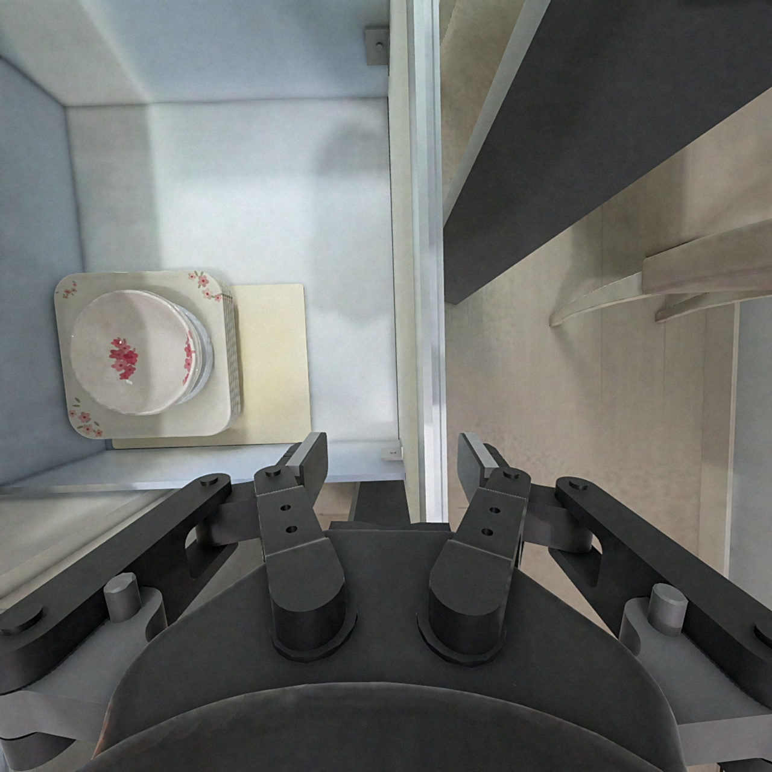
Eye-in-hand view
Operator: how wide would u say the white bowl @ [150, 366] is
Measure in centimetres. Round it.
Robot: roughly 16 cm
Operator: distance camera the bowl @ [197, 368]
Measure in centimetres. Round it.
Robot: 42 cm.
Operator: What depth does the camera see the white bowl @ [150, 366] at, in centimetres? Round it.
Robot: The white bowl @ [150, 366] sits about 46 cm away.
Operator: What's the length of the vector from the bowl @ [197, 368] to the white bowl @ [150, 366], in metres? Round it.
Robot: About 0.10 m apart.
